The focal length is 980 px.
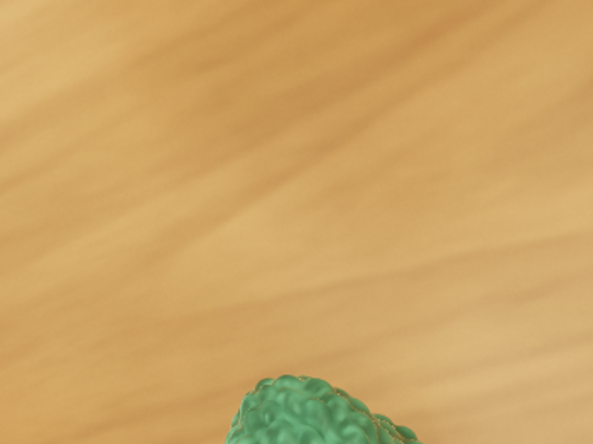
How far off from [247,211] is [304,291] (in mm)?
17

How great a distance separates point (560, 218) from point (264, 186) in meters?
0.047

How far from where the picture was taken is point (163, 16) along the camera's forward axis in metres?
0.154

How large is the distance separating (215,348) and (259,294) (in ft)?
0.050

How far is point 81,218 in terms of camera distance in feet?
0.572

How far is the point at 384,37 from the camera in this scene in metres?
0.148

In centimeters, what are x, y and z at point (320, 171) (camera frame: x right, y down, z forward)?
(0.4, -0.8, 16.0)

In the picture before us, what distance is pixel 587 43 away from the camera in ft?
0.465

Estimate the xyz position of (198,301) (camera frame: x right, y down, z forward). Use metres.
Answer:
(-0.018, 0.014, 0.176)

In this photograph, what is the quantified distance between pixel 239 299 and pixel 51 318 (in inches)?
1.51

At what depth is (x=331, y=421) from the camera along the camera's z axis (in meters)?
0.095

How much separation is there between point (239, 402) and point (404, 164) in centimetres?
5.8

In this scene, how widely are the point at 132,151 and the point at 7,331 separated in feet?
0.163

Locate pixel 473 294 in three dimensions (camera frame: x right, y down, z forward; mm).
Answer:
(29, 12, 164)

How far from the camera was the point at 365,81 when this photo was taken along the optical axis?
5.96 inches

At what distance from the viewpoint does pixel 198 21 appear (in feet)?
0.502

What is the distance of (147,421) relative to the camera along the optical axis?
0.191 metres

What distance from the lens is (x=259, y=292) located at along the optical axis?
173 millimetres
